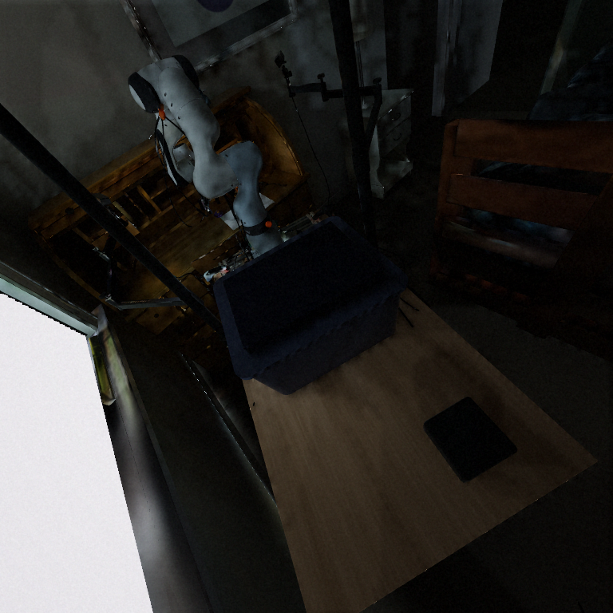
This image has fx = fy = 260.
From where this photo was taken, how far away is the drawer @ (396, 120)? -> 6.6 ft.
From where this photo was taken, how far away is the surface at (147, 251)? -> 2.1 ft.
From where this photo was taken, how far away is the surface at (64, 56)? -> 3.7 ft.
